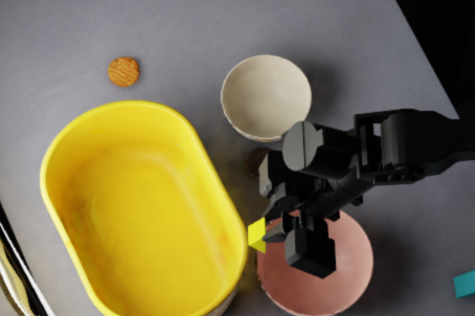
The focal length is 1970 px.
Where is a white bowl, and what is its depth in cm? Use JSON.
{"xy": [277, 97], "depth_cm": 263.5}
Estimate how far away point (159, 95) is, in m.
2.648
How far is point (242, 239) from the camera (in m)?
2.431
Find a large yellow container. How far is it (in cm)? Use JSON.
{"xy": [157, 198], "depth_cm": 259.6}
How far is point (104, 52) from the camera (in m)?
2.672
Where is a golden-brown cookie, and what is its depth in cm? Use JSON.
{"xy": [119, 74], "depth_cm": 265.2}
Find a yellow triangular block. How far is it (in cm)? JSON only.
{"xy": [254, 241], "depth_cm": 237.9}
